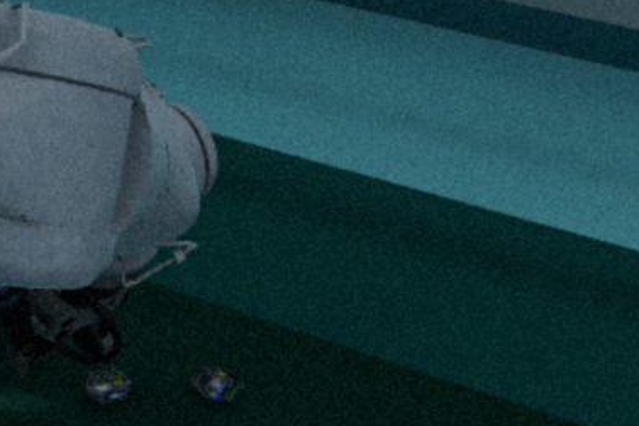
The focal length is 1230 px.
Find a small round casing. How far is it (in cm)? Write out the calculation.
Location: (102, 384)
Opposite edges: (86, 389), (131, 382)
Size in pixels = √((131 - 86)² + (389 - 382)²) = 46 px
Real size ≈ 4.0 cm
Distance from the camera = focal length × real size / size in pixels = 1230 × 4.0 / 46 = 107.0 cm
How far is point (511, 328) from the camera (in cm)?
118.6
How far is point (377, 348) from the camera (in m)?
1.146
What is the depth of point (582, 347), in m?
1.166
